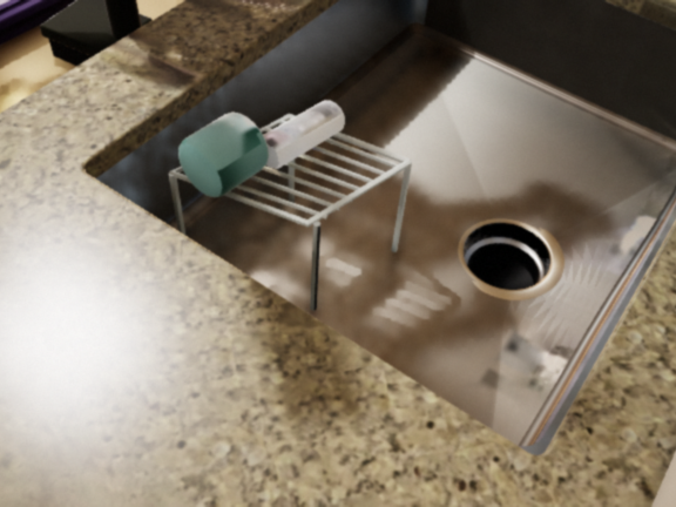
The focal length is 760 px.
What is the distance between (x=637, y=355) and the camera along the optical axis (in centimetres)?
49.4

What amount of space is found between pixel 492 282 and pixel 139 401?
444mm

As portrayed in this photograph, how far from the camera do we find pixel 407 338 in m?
0.675

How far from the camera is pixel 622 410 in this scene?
1.533 ft

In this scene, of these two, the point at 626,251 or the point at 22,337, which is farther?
the point at 626,251

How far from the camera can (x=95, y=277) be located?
51.3 cm

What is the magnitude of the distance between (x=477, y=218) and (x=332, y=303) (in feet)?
0.617

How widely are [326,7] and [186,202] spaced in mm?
241

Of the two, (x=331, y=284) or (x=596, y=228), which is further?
(x=596, y=228)

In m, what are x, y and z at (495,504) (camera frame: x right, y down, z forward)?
(0.089, 0.141, 0.425)

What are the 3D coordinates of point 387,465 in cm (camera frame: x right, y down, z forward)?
(2.9, 12.2, 43.7)

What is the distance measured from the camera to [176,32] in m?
0.693

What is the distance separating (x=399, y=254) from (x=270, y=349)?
0.928ft

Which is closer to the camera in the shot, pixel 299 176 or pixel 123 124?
pixel 123 124

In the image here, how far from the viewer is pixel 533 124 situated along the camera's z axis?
34.30 inches

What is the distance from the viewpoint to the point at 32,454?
43.2cm

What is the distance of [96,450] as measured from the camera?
0.436m
